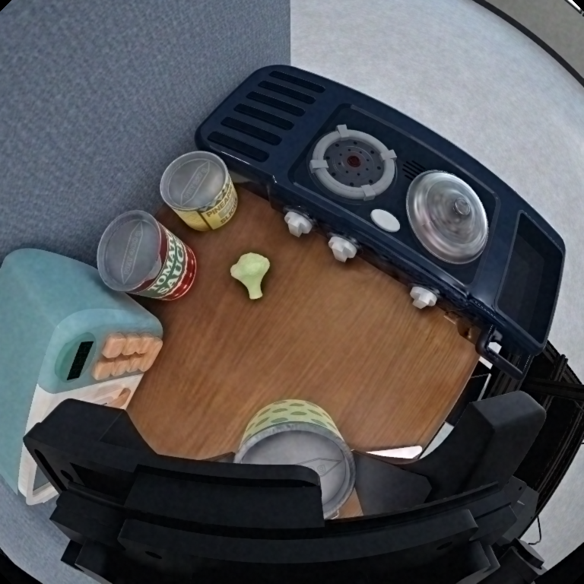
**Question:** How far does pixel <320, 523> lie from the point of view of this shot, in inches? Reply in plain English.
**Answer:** The camera is separated from pixel <320, 523> by 1.1 inches.

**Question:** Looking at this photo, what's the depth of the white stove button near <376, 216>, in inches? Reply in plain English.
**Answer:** Looking through the camera, the white stove button near <376, 216> is about 9.2 inches away.

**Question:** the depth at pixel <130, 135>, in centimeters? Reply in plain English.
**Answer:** Along the camera's viewing axis, pixel <130, 135> is 19.2 centimeters out.

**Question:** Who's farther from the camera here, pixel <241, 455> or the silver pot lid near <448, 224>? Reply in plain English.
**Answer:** For pixel <241, 455> versus the silver pot lid near <448, 224>, the deeper object is the silver pot lid near <448, 224>.

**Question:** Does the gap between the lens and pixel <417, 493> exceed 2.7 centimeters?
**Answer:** Yes

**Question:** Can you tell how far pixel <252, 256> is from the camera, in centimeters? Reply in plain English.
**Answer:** Pixel <252, 256> sits 24.6 centimeters from the camera.

